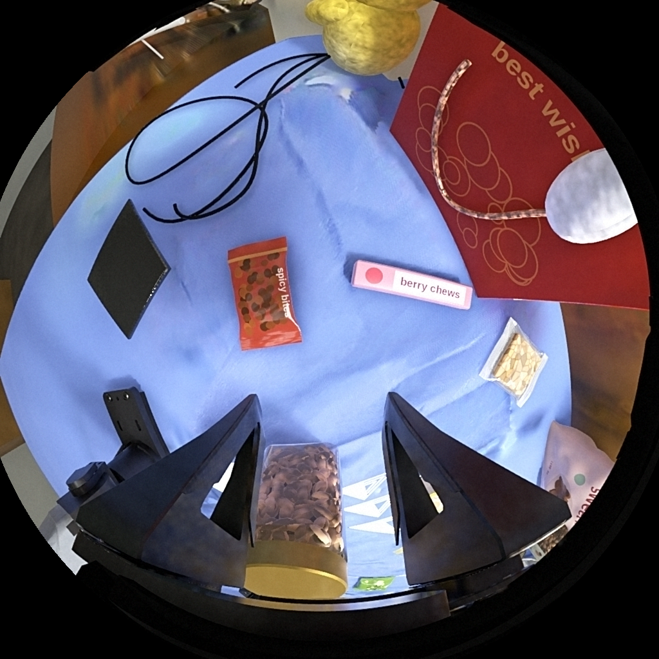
Prompt: What distance is the clear snack packet at (526,366) from the camera at? A rough figure will do.
Response: Its depth is about 8 in.

Prompt: From this vantage point, how far off is the black cable at (177,212)? A rough figure will do.
Response: Somewhere near 7 in.

Prompt: Report the depth value at the pink box at (394,275). A rough figure will do.
Response: 7 in.

Prompt: what depth is the red snack packet at (257,277) at
A rough figure will do.
Response: About 8 in from the camera.

Prompt: Which one is more in the foreground, pixel (131,443) or pixel (457,178)?
Response: Pixel (457,178), it seems.

Prompt: From the camera, how far is pixel (238,96)? A rough figure will do.
Response: It's 7 in away.

Prompt: How far is pixel (395,576) from where the picture was taken? A rough figure will do.
Response: Roughly 10 in.

